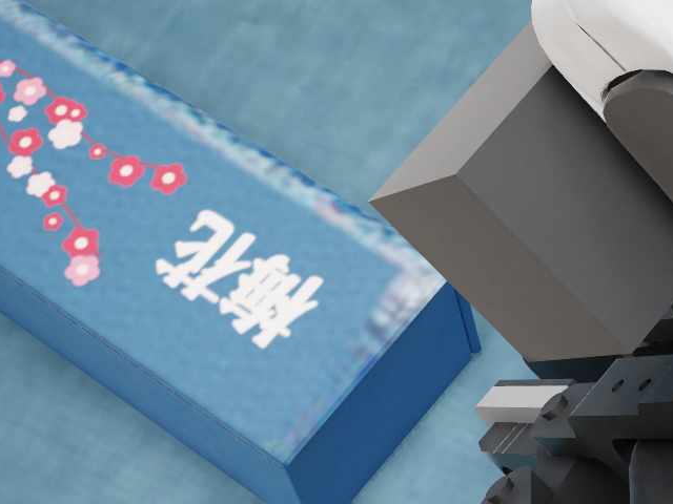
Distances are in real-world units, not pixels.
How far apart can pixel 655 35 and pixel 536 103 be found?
0.023m

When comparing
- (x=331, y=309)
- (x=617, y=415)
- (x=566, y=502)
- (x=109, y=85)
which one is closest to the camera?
(x=617, y=415)

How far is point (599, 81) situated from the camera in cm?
20.1

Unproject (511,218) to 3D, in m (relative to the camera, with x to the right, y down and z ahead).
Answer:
(0.017, -0.003, 0.206)

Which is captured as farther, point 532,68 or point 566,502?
point 566,502

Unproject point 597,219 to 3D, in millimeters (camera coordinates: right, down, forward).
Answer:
(25, -3, 209)

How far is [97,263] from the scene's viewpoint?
0.434 m

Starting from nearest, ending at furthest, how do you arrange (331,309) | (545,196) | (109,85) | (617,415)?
1. (545,196)
2. (617,415)
3. (331,309)
4. (109,85)

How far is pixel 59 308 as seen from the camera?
1.413ft

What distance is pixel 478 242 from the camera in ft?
0.703

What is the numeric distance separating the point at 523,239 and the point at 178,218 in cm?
23.5

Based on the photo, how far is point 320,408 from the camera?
0.407 metres

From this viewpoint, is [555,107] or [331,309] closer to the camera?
[555,107]

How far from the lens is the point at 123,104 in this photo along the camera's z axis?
45.3cm

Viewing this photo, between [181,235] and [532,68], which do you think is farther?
[181,235]

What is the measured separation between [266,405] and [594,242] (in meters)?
0.207

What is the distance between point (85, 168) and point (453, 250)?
0.770ft

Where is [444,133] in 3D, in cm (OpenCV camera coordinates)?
(1.1, -1.2, 22.4)

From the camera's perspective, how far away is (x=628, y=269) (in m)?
0.209

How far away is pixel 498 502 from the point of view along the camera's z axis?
1.101 ft

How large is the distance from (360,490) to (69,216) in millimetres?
82

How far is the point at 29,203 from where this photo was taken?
1.458 ft

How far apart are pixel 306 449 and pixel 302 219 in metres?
0.050
